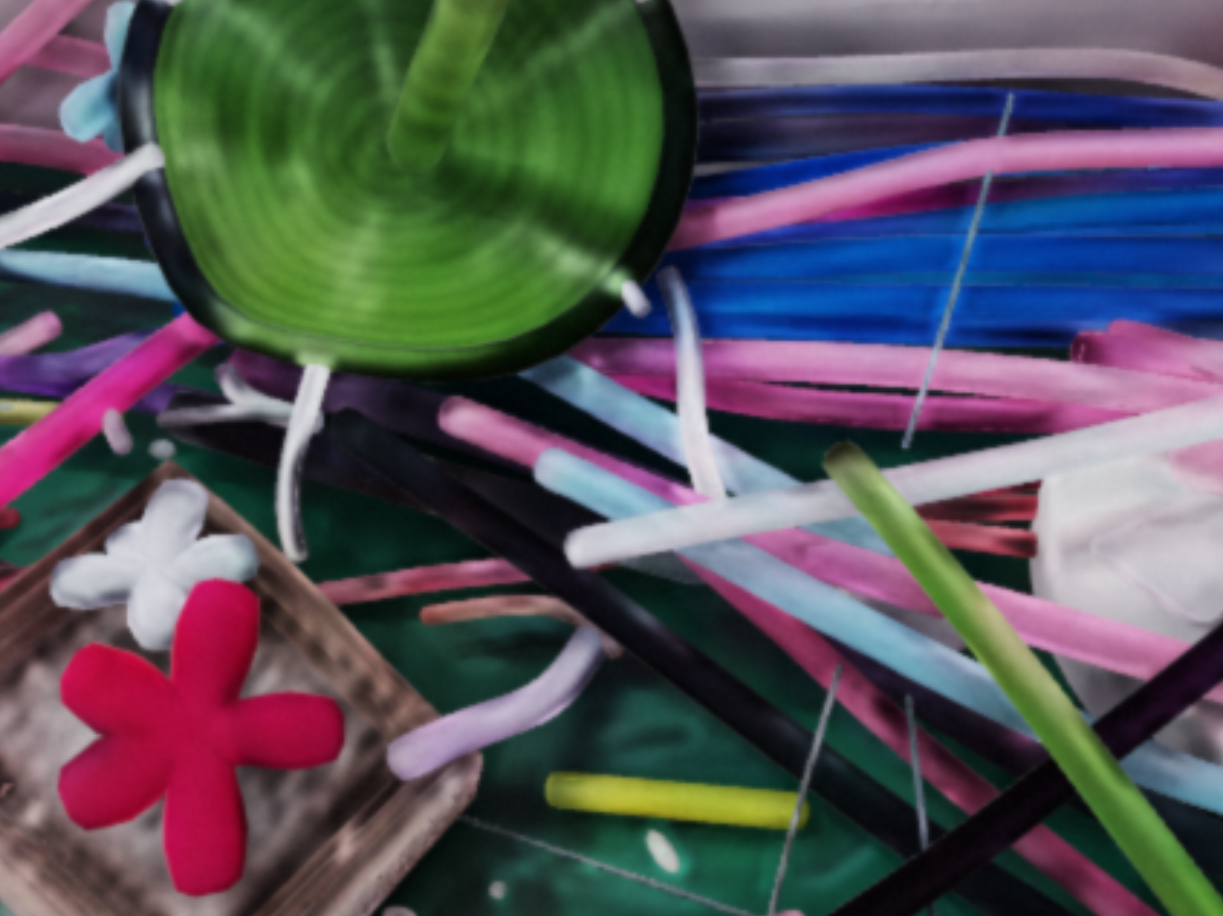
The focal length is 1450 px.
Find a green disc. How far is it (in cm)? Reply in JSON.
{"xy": [423, 169], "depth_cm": 31.6}
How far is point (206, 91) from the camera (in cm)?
30.3
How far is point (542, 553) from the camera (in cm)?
28.5
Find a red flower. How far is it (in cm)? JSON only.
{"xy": [111, 781], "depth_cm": 24.2}
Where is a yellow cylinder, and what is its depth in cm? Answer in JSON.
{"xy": [692, 801], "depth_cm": 27.3}
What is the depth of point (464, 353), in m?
0.285
